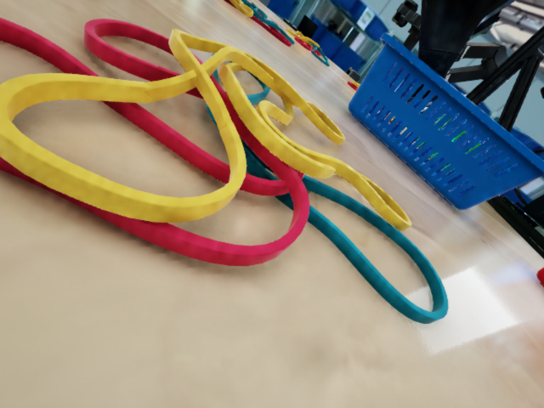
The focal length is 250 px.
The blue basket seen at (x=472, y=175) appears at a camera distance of 7.2 inches.
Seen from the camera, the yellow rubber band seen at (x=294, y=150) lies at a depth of 2.1 inches.
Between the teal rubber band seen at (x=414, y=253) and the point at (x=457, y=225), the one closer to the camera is the teal rubber band seen at (x=414, y=253).
